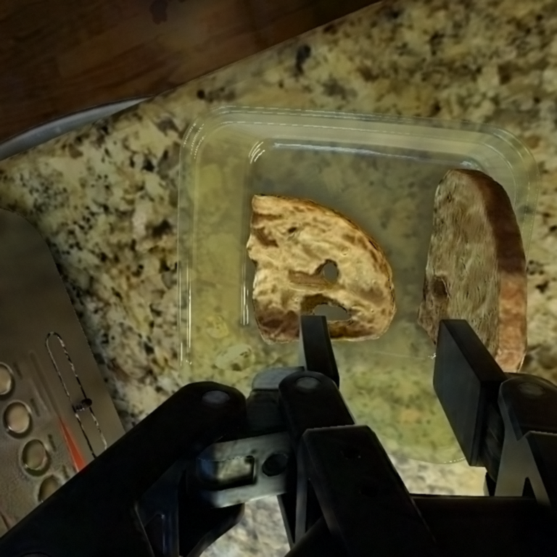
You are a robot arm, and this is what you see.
From this vantage point, how far off is pixel (353, 6)? (Unit: millimetres) Just the number.
1164

Pixel (148, 418) — depth? (Unit: millimetres) Just the number.
110

How do pixel (88, 40) and pixel (41, 467) compare, which is closer to the camera?
pixel (41, 467)

Checking: how far is pixel (286, 537) from my camera right now? (Unit: millimetres) Just the number.
418

Which is at a greater distance from the camera, pixel (402, 49) or pixel (125, 84)?
pixel (125, 84)

Q: distance between pixel (353, 6) and pixel (125, 84)? (Unit: millimetres) Just the number.
521

